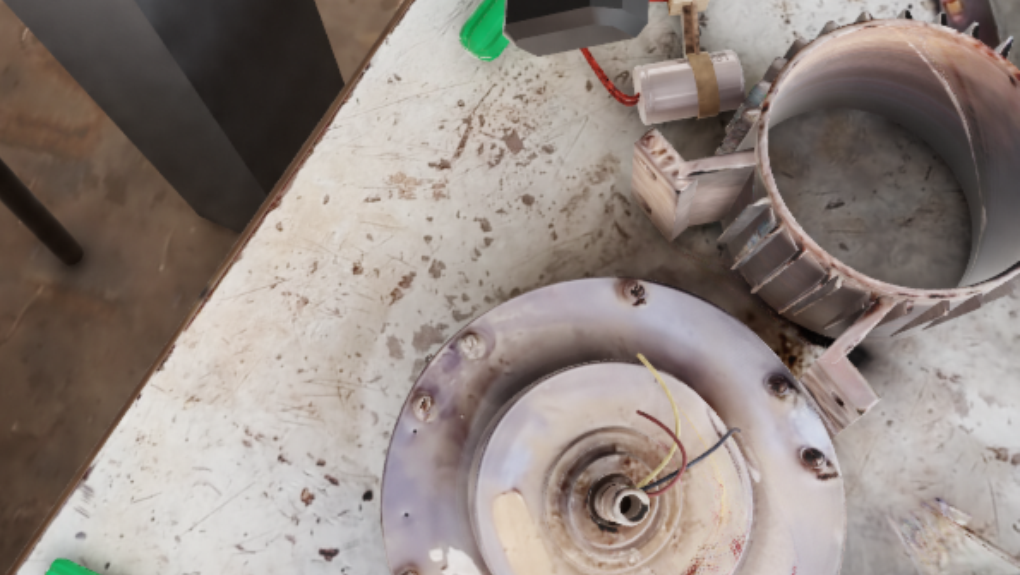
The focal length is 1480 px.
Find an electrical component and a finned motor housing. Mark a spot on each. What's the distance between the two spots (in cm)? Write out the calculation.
Electrical component: pixel (676, 93), depth ≈ 70.8 cm
Finned motor housing: pixel (894, 79), depth ≈ 68.0 cm
Offset across the image ≈ 9.4 cm
Depth offset = 70.8 - 68.0 = 2.8 cm
Distance = √(offset across the image² + depth offset²) = √(9.4² + 2.8²) = 9.8 cm
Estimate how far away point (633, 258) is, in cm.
71.4
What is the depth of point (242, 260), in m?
0.73
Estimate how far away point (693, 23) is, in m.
0.72
